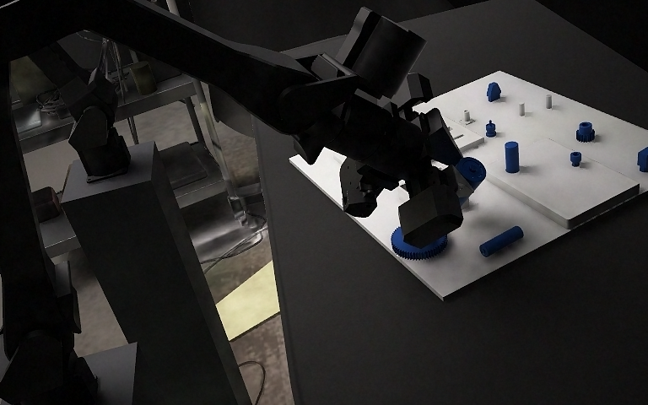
Kindly provide the distance between the blue cylinder peg at (513, 159) and the thin blue cylinder at (497, 240). Use millimetres. Roughly 137 millimetres.
Give me the range from the camera to the dark tin at (146, 78). Use millimetres. Roughly 2131 millimetres.
Is it the case that the spot at (274, 44) lies farther from the camera than the spot at (450, 219)? Yes.
In this picture, how far from the camera is the thin blue cylinder at (497, 240) (millimetres)? Roughly 723 millimetres.
For this image, determine the depth of the cart at (211, 184). Use millimetres. Roughly 2345 millimetres.
Depth to the blue cylinder peg at (513, 159), please. Use millimetres. Roughly 814 millimetres.
Under 4000 millimetres from the camera, the spot at (230, 195)? Yes.
Can you tell how far the spot at (184, 176) is from the camera (millimetres)? Roughly 2368 millimetres.
